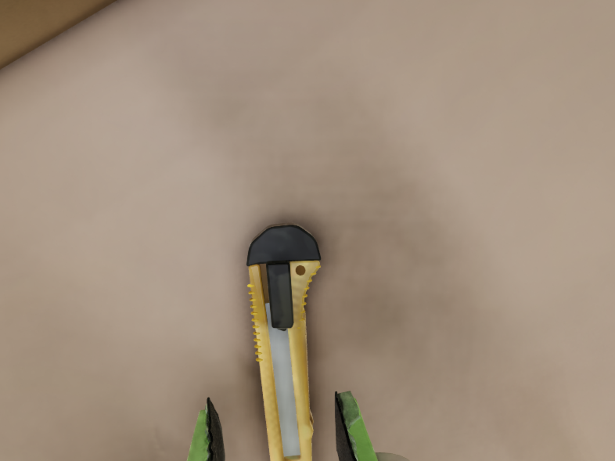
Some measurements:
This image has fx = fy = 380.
> Can you tell how far the yellow box cutter located at [284, 337] is from the camera?
7.5 inches
> How far is point [598, 351] to the yellow box cutter located at [284, 337]?
6.8 inches
> Which one is closer up, point [148, 300] or point [598, 351]?
point [148, 300]
> How far away does point [389, 54] sit from the point where this was shot?
7.3 inches
> How far off is point [409, 124] from whoever took this picture?
7.5 inches
> From this vantage point, how far off is point [129, 175]?
7.1 inches
> What depth does the camera see point [175, 241] at?
7.4 inches
